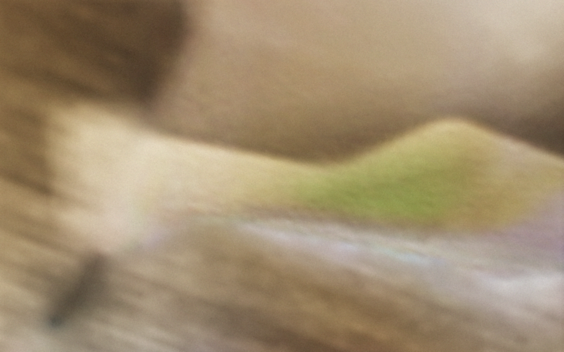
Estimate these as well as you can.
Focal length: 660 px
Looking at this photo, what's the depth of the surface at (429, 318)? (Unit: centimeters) 11.0 cm
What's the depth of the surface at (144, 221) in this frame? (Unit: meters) 0.103 m
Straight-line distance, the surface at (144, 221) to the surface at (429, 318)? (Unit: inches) 2.0 in
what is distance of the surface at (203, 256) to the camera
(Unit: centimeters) 10.5 cm
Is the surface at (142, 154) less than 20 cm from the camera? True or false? true
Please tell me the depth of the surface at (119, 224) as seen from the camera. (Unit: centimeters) 10.3 cm
